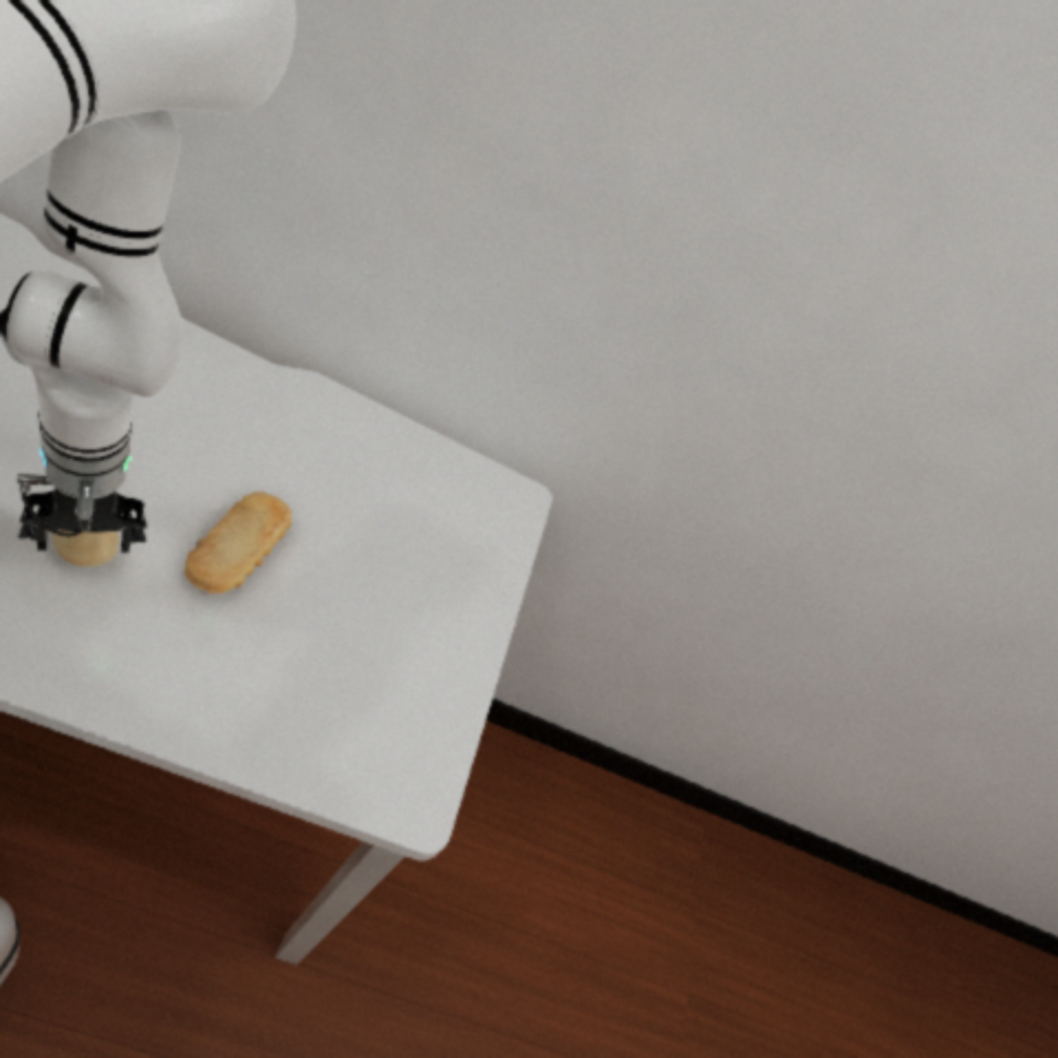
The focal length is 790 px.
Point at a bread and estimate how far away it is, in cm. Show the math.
Position in the image: (245, 532)
Edges: (196, 588), (281, 498)
Span in the image = sqrt((281 - 196)**2 + (588 - 498)**2) = 124 px
Actual span ~ 15.2 cm
Distance from the camera = focal length * actual span / span in the image = 790 * 15.2 / 124 = 96.8 cm
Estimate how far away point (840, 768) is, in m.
1.726
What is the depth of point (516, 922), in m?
1.568
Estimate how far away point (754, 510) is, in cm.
123.9
